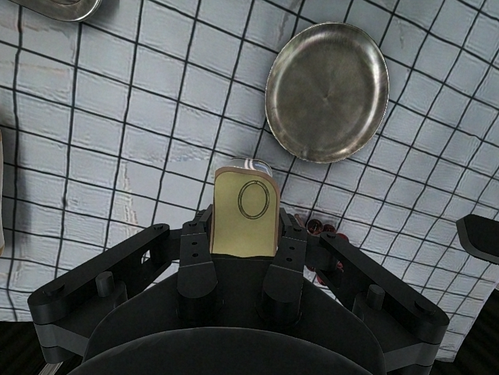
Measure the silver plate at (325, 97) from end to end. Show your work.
True size: about 13.9 cm
Edges: (264, 92), (389, 92)
Size in the image = 389 - 264 = 125 px
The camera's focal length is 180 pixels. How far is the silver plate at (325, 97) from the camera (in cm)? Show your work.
Distance = focal length * true size / size in the image = 180 * 13.9 / 125 = 20.0 cm
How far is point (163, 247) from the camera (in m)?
0.103
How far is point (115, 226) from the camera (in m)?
0.219
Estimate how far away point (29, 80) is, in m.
0.171
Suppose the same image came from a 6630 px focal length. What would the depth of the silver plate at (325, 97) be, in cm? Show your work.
Distance = focal length * true size / size in the image = 6630 * 13.9 / 125 = 737.3 cm
